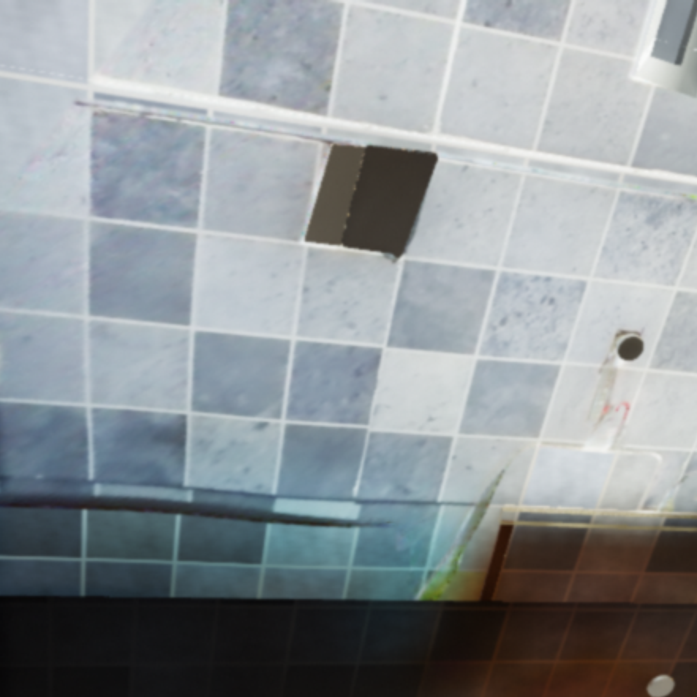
the dark brown block at 392,190 size along longest axis - 11.3 cm
the dark brown block at 392,190 aperture needed - 7.3 cm
the dark brown block at 392,190 camera distance - 89.0 cm
